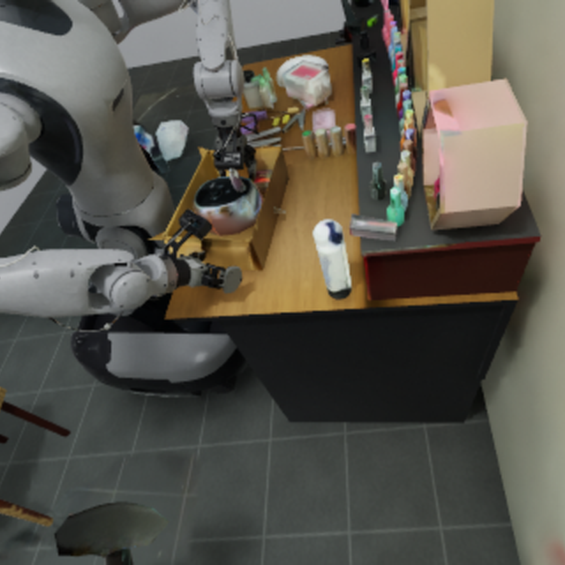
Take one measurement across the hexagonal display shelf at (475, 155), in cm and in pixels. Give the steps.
Real size ≈ 21.3 cm
Edge pixels: (472, 84), (478, 225)
Apparent size = √((478 − 472)² + (225 − 84)²) = 141 px
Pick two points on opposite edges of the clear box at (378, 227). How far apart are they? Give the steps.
Real size ≈ 8.4 cm
Edge pixels: (349, 224), (396, 230)
Apparent size = √((396 − 349)² + (230 − 224)²) = 47 px
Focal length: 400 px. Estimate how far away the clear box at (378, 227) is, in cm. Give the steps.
Depth = focal length × real size ÷ apparent size = 400 × 8.4 ÷ 47 = 71.5 cm
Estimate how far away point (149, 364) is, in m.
1.45
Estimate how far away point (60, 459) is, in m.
1.67
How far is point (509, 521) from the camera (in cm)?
123.6
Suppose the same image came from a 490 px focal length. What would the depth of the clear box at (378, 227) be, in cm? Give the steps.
Depth = focal length × real size ÷ apparent size = 490 × 8.4 ÷ 47 = 87.6 cm
